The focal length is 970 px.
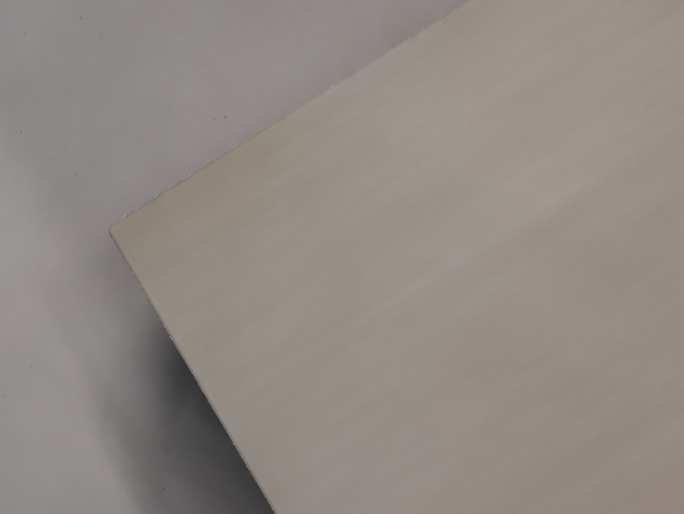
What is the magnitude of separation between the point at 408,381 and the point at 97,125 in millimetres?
118

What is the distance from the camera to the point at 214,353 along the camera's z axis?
0.563ft

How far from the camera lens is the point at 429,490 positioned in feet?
0.544

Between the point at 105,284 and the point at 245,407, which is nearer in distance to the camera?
the point at 245,407

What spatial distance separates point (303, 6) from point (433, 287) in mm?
101

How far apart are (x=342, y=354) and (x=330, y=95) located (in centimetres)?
4.6

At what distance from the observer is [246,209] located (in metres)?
0.173

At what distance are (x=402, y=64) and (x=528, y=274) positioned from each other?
0.141ft

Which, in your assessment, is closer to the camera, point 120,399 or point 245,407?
point 245,407

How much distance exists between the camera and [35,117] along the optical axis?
246mm

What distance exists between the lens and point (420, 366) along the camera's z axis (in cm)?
16.7

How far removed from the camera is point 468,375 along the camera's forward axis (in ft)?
0.546

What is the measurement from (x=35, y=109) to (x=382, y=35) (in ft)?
0.292

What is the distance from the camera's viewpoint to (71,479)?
0.783 ft

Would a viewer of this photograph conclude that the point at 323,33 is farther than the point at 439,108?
Yes

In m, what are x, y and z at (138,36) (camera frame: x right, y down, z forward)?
(-0.051, -0.055, 0.244)

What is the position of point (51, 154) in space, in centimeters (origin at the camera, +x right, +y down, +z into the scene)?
(-7.3, -2.6, 24.5)

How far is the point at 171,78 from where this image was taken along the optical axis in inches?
9.54

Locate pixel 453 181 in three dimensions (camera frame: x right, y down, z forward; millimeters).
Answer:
(19, -13, 169)

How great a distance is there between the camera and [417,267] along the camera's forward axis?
169 millimetres
